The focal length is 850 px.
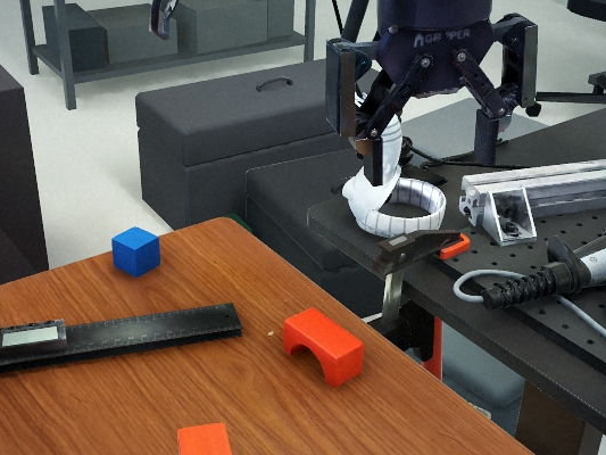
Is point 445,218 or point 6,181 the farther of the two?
point 6,181

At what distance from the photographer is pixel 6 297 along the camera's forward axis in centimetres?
71.6

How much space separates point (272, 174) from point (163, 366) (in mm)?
1466

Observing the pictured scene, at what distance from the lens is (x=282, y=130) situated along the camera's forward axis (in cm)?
221.9

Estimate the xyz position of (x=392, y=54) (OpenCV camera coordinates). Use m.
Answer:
(0.058, -0.112, 0.547)

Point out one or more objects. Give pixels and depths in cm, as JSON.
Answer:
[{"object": "blue block", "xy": [130, 256], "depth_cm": 74.0}, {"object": "orange arch block", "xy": [304, 328], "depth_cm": 64.2}]

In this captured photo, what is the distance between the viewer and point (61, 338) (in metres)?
0.64

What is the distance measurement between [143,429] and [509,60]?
0.36 meters

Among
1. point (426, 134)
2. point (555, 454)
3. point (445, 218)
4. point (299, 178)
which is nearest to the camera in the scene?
point (555, 454)

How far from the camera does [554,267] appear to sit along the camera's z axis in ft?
2.39

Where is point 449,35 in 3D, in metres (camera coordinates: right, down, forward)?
(0.095, -0.125, 0.551)

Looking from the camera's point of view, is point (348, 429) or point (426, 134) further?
point (426, 134)

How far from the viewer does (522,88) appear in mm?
583

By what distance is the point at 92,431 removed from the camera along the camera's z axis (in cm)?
58.3

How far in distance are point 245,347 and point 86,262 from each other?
0.19 metres

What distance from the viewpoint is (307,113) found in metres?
2.24

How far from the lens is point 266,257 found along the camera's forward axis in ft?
2.57

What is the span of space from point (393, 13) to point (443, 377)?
1217mm
